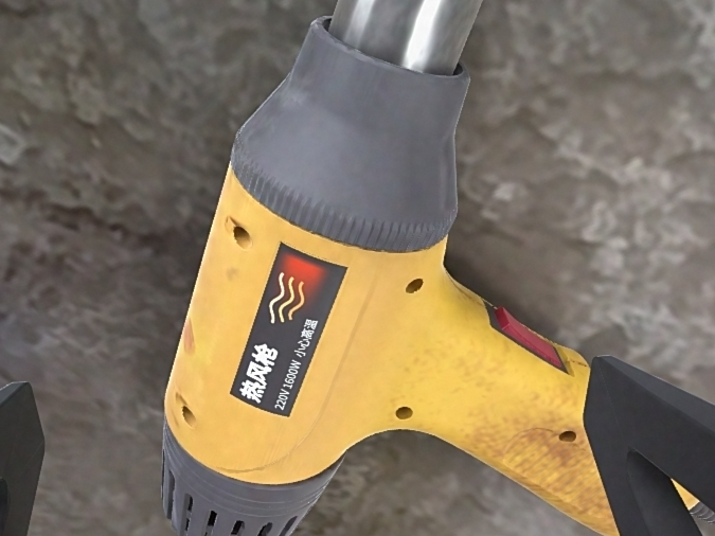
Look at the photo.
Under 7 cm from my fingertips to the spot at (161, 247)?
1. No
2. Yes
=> 1.
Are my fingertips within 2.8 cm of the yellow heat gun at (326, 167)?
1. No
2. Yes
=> 1.
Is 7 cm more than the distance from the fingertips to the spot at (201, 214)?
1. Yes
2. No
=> 2.
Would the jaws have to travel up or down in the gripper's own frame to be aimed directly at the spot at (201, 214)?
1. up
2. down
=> 2.
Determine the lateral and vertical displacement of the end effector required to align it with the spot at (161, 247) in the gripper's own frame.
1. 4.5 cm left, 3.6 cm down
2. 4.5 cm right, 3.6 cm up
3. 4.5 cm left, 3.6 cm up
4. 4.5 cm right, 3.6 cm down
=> 1.
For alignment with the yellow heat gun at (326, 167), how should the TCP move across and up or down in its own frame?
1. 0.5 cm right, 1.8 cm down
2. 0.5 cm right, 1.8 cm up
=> 2.
